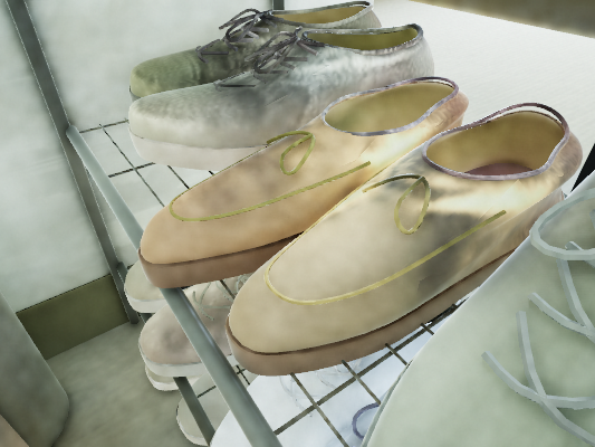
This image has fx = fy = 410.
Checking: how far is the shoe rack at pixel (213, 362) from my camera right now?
Looks like 0.227 m.

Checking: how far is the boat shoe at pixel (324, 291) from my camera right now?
Looks like 0.213 m.

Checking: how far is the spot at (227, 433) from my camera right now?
Looks like 0.352 m.

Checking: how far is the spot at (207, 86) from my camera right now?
Looks like 0.371 m.

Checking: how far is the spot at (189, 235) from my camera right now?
Looks like 0.249 m.

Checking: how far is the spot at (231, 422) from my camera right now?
Looks like 0.358 m.

